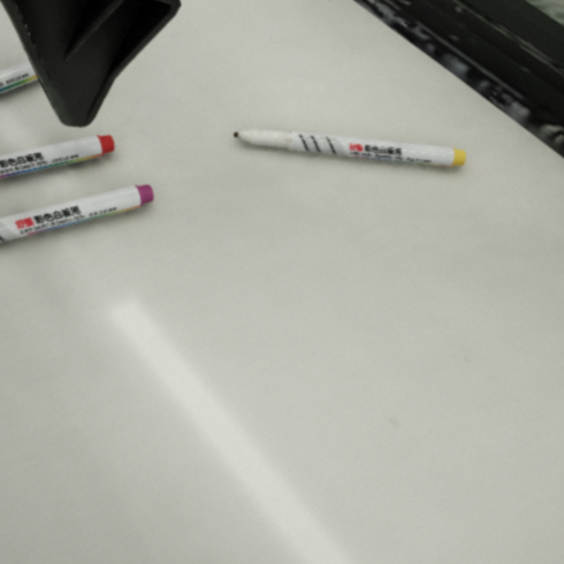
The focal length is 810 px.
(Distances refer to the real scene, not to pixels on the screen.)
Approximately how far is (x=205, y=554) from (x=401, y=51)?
361mm

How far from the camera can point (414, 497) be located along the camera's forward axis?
0.320 metres

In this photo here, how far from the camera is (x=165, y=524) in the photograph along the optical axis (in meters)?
0.293

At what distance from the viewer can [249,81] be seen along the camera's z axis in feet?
1.561

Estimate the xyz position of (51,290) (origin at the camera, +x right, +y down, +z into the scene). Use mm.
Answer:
(-101, 3, 349)

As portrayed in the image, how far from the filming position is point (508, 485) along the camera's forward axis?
33.2 centimetres

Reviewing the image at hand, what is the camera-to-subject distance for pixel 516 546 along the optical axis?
1.036ft

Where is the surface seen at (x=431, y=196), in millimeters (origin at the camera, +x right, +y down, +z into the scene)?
(80, -47, 438)

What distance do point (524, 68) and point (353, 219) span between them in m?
0.199

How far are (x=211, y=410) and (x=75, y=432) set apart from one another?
0.054 m

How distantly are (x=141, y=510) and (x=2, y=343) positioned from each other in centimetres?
9.1

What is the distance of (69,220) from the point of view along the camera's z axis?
368mm

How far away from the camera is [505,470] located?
0.336 meters

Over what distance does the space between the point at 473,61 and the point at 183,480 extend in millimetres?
348

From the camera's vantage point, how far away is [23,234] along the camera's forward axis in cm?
35.9

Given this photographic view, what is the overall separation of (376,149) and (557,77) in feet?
0.543

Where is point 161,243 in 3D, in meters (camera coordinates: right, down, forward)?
(-0.057, -0.019, 0.379)

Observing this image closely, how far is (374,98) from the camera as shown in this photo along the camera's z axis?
48.8 cm
